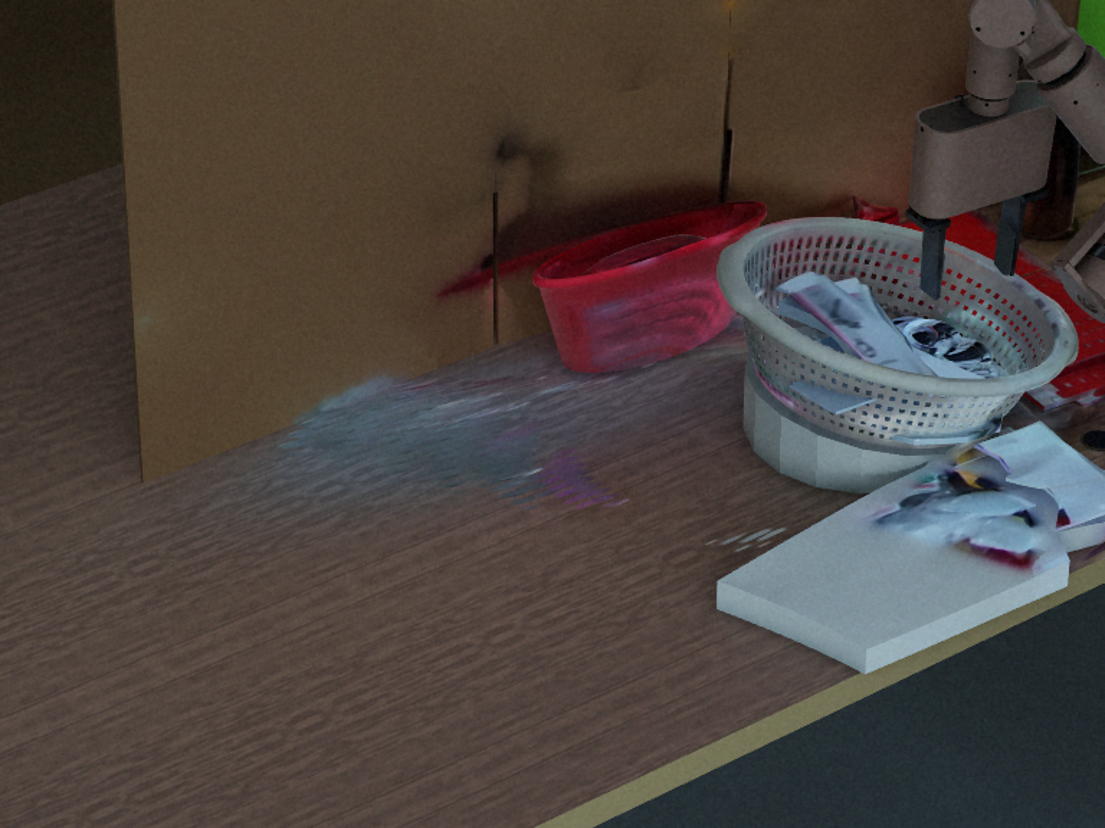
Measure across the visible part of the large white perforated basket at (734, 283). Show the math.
Actual span ≈ 32.5 cm
Edge pixels: (716, 278), (1039, 386)
Span in the image = √((1039 − 716)² + (386 − 278)²) = 341 px
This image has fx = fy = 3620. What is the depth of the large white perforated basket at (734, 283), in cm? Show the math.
Depth = focal length × actual span ÷ span in the image = 3620 × 32.5 ÷ 341 = 345.0 cm
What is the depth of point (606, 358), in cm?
367.1
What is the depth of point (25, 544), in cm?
344.1
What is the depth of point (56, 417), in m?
3.621
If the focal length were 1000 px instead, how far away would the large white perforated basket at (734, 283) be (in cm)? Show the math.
Depth = focal length × actual span ÷ span in the image = 1000 × 32.5 ÷ 341 = 95.3 cm
